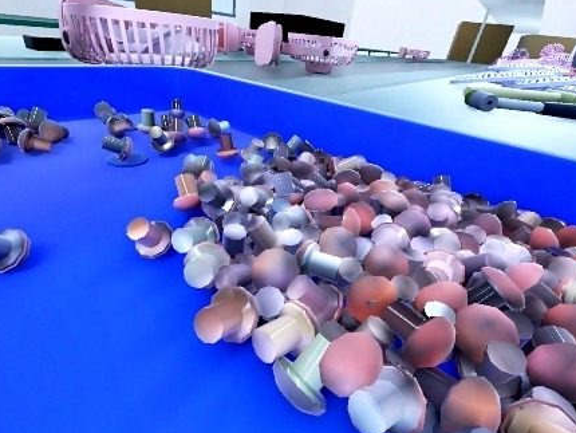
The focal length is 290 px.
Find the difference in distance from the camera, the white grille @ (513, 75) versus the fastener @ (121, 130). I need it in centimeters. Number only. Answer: 51.5
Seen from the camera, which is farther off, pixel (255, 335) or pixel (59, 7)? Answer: pixel (59, 7)
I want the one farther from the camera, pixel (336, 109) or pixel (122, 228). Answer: pixel (336, 109)
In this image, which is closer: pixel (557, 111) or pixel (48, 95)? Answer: pixel (48, 95)
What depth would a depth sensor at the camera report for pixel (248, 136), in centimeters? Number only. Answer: 20.4
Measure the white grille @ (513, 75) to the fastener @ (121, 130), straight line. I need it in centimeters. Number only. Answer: 82.6
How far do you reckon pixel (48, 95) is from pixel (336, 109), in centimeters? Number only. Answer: 18.0
